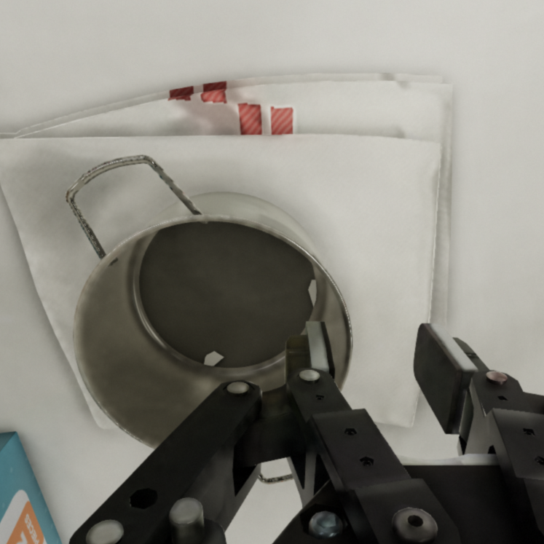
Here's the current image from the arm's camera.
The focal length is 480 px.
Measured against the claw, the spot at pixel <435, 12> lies right.
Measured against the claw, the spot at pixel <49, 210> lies left.
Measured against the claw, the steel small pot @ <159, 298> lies left.
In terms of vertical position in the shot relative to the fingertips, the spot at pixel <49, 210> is further up.
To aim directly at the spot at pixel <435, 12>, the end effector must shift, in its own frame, up.
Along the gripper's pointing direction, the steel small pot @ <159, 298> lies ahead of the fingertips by 0.05m.
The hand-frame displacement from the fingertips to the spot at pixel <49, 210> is 0.12m to the left, 0.04m up and 0.05m forward.
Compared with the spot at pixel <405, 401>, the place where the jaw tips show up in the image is higher.
